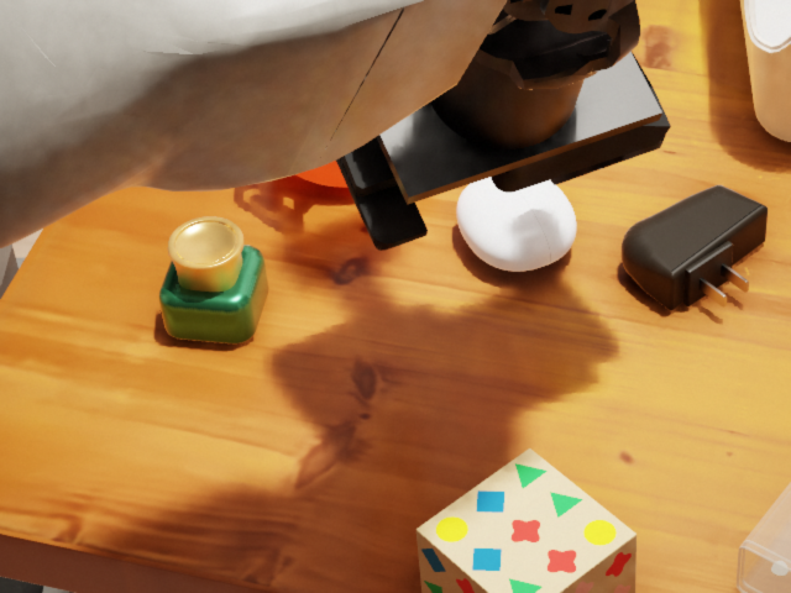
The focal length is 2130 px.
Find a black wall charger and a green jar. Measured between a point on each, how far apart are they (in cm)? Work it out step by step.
Black wall charger: pixel (701, 227), depth ≈ 89.2 cm
Green jar: pixel (195, 282), depth ≈ 87.8 cm
Difference in the image plane ≈ 21.2 cm
Depth difference = 89.2 - 87.8 = 1.4 cm
Distance = sqrt(difference in the image plane^2 + depth difference^2) = sqrt(21.2^2 + 1.4^2) = 21.2 cm
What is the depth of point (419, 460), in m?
0.841
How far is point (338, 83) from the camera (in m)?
0.597
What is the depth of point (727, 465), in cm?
82.9
